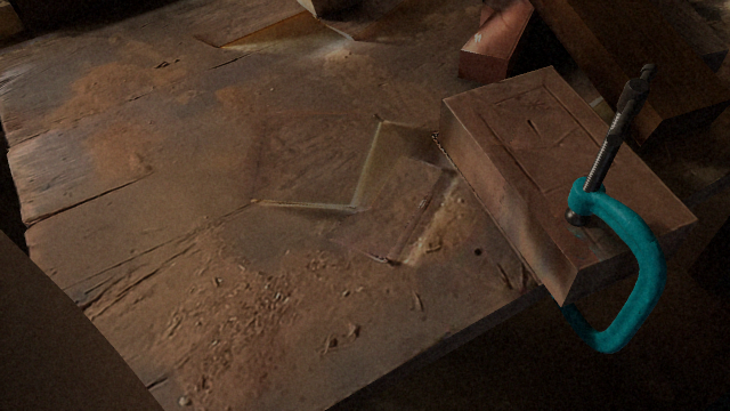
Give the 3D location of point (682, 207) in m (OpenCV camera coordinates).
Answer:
(0.236, 0.001, 0.435)

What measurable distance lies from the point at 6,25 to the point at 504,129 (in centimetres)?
59.1

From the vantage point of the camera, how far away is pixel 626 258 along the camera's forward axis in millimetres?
427

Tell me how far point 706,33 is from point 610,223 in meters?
0.323

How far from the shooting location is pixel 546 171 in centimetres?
46.2

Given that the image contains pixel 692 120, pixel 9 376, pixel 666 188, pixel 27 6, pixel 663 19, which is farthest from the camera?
pixel 27 6

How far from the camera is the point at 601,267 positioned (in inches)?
16.53

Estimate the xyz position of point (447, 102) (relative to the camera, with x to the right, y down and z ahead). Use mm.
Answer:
(73, -91, 515)

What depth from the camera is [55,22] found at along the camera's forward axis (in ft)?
2.319

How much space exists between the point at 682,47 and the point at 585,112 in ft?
0.460

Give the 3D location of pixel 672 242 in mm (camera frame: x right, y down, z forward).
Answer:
(231, 28, 441)

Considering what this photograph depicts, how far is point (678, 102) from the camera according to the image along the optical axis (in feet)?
1.679

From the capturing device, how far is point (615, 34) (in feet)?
1.801

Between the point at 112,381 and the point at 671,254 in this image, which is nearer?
the point at 112,381

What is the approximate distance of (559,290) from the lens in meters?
0.442

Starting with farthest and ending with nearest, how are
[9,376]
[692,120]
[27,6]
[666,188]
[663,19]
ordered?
[27,6], [663,19], [692,120], [666,188], [9,376]

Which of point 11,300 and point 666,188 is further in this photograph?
point 666,188

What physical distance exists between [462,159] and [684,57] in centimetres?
23.1

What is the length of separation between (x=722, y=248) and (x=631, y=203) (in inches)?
40.85

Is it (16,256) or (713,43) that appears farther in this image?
(713,43)

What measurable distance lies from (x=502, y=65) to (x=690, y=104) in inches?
6.71

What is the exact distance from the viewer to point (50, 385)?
0.84 inches

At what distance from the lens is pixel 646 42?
0.548m
